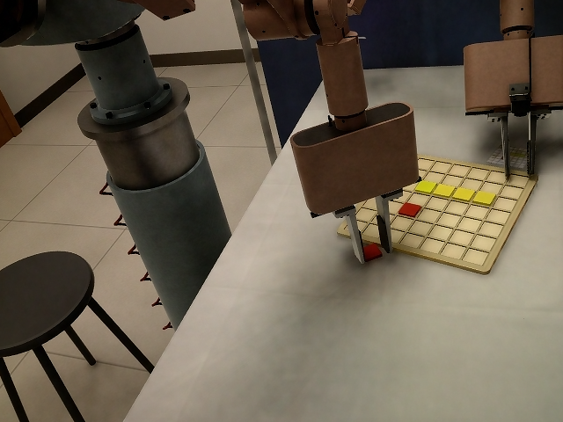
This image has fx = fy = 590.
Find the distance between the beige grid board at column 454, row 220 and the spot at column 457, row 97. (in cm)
~37.4 centimetres.
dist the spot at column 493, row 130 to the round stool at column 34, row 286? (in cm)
~105.7 centimetres.
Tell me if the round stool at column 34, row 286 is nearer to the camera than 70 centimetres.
No.
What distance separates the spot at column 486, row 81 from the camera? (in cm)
~87.2 centimetres.
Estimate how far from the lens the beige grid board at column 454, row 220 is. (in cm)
~84.4 centimetres.
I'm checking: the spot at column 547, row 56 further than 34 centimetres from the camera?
Yes.
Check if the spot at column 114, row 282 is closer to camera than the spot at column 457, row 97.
No.
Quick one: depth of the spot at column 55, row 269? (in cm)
~141.3 centimetres.
